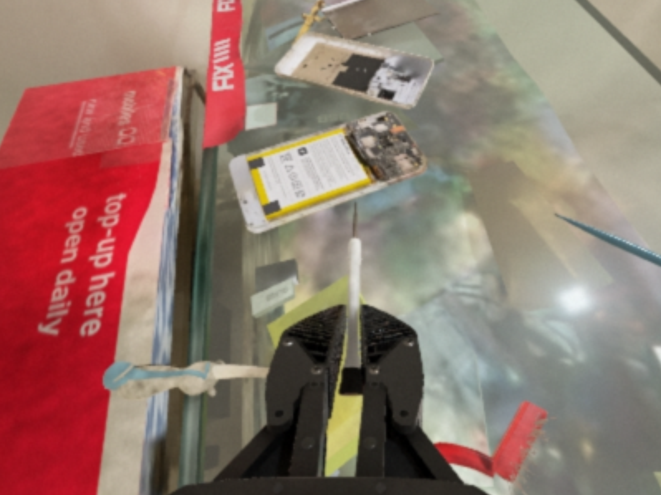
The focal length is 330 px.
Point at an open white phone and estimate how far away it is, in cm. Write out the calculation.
Pixel: (310, 186)
Edge pixels: (257, 192), (410, 136)
Apparent size = sqrt((410 - 257)**2 + (192 - 136)**2) = 163 px
Actual size ~ 13.9 cm
Distance from the camera = focal length * actual size / apparent size = 330 * 13.9 / 163 = 28.1 cm
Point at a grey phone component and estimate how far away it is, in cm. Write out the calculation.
Pixel: (408, 70)
Edge pixels: (376, 72), (422, 83)
Apparent size = sqrt((422 - 376)**2 + (83 - 72)**2) = 47 px
Actual size ~ 4.9 cm
Distance from the camera = focal length * actual size / apparent size = 330 * 4.9 / 47 = 34.4 cm
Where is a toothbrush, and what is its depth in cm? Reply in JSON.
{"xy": [202, 371], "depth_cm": 19.4}
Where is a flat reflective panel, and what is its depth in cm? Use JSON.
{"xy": [355, 15], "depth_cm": 41.0}
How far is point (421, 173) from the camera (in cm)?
28.1
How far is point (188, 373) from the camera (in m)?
0.194
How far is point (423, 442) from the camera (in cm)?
10.9
